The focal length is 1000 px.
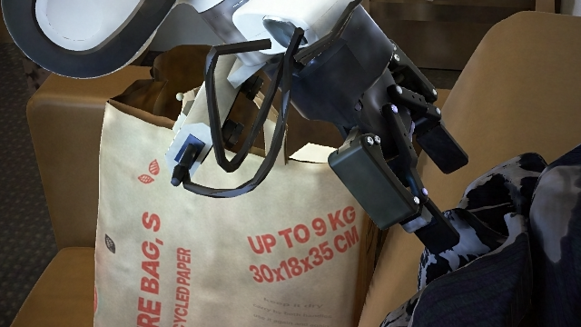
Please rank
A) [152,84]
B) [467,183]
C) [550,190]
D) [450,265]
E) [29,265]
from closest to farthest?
[550,190], [450,265], [467,183], [152,84], [29,265]

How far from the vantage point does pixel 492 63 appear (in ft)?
3.402

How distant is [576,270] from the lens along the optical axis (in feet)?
1.961

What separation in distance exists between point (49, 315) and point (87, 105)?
0.284m

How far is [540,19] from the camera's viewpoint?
1.088m

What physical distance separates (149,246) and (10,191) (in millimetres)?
1438

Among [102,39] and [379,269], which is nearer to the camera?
[102,39]

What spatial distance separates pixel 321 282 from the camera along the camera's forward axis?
100.1 centimetres

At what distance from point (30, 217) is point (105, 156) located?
4.375ft

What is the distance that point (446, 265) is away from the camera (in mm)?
705

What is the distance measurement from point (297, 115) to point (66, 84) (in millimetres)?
351

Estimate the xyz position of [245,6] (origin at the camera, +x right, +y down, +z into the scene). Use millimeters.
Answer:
(-26, -91, 580)

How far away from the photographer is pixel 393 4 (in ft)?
8.058

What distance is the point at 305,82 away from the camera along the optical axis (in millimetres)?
613

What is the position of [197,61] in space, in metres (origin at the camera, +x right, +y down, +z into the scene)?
(-0.109, -0.120, 1.170)

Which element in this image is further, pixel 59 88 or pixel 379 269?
pixel 59 88

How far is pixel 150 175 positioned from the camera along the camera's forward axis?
39.53 inches

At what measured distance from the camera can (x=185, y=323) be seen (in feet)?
3.534

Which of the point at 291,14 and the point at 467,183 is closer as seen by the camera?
the point at 291,14

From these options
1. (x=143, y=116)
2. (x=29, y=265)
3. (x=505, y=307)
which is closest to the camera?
(x=505, y=307)

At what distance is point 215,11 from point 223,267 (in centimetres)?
46.7

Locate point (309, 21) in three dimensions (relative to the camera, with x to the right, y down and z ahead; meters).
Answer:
(0.010, -0.077, 0.542)

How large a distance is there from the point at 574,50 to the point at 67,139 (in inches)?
27.10
